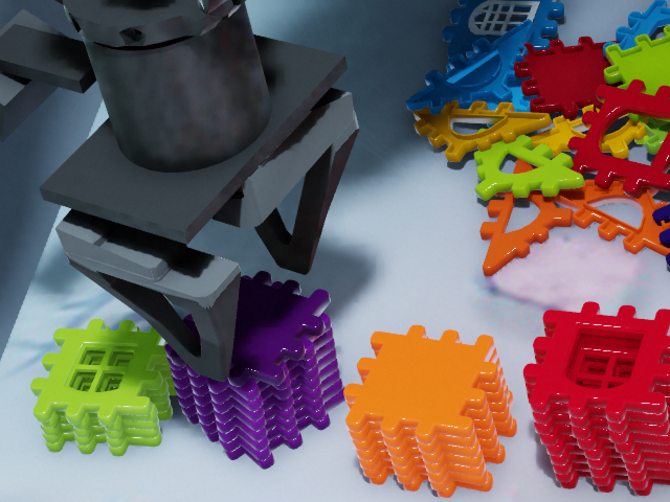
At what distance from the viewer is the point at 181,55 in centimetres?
69.7

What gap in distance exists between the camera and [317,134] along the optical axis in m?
0.76

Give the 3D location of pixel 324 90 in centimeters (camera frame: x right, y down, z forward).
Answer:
(-0.4, -5.8, 75.5)

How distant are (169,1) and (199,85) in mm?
32

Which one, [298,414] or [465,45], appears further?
[465,45]

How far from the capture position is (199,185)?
721 millimetres

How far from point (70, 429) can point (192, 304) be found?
0.15m

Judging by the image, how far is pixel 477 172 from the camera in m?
0.92

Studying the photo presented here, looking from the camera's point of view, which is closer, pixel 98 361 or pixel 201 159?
pixel 201 159

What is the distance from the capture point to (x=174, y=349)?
0.79 metres

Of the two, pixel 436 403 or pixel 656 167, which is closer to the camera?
pixel 436 403

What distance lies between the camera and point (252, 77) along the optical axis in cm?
72.4

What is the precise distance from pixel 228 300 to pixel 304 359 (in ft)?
0.27

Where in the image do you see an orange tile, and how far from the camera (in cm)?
(450, 487), 79.6 cm

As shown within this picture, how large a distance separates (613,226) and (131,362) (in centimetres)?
21.2

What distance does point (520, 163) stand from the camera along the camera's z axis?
92.4 centimetres

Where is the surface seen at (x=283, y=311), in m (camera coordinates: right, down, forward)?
(-0.020, 0.024, 0.820)

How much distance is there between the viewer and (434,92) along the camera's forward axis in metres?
0.97
